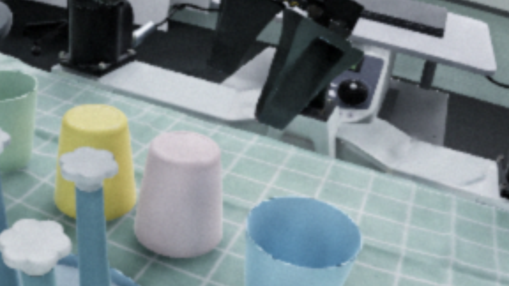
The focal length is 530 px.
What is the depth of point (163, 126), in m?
0.615
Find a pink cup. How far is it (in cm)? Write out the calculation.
Pixel: (191, 230)
Opposite edges: (178, 131), (178, 257)
Span in the image = 257 − 131 = 126 px
True span ≈ 10.2 cm
Distance from the camera = focal length × true span / span in the image = 530 × 10.2 / 126 = 42.9 cm
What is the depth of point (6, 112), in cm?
44.7
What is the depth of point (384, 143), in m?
0.760
